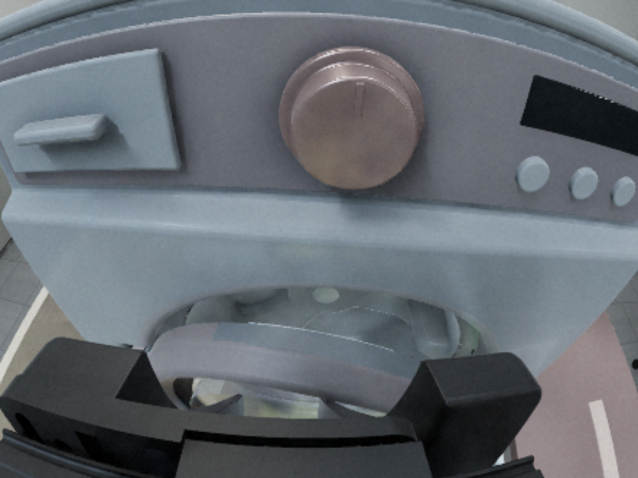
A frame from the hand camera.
In the plane at right angles to the fingers, the tool must move to align with the washing machine soap drawer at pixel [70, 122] by 3.3 inches to the left and 5.0 inches up.
In the plane at right angles to the fingers, the tool must move to align with pixel [233, 204] by 0.8 inches to the left and 3.4 inches up.
In the plane at right angles to the fingers, the tool must move to align with pixel [452, 303] by 3.3 inches to the right and 1.5 inches up.
In the plane at right angles to the fingers, the tool must move to align with pixel [608, 226] by 6.9 inches to the right and 3.3 inches up.
The distance from the camera to the washing machine soap drawer is 4.4 inches.
The axial distance from the jaws to pixel [452, 303] is 0.9 inches.
Along where the gripper points, the separation between its tips and pixel [608, 226] is 0.7 inches.
